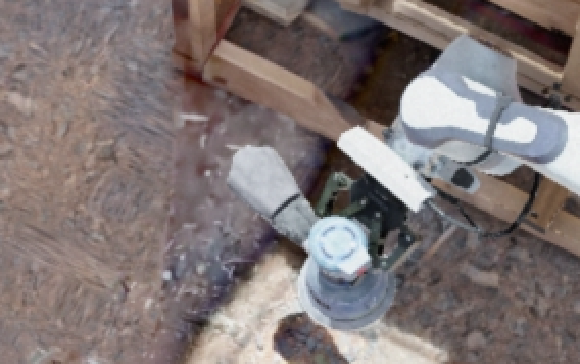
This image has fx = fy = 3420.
Any idea how far the spot at (554,207) is from the spot at (429,154)? I need it in m. A rough figure will do. Just the number. 0.5
What distance separates the spot at (529,142) from the camera? I need it in m. A rough figure will do. Just the number. 4.0
how far away is the spot at (429,154) from the camera in this shot
I need it in m. A rough figure will do. Just the number. 4.2
What's the range from the camera to the spot at (450,27)? I need it in m. A rough figure will do. Just the number. 4.7
What depth does the camera see the spot at (436,158) at? I need it in m. A rough figure will do. Just the number. 4.2
how far away is the spot at (554,207) from the camera in this shot
I need it in m. A rough figure will do. Just the number. 4.6
camera to the spot at (503,60) distance pls
I need it in m. A rough figure will do. Just the number. 4.2
What is the distance between the camera and the spot at (511,99)? I need it in m. A rough figure will do. Just the number. 4.0
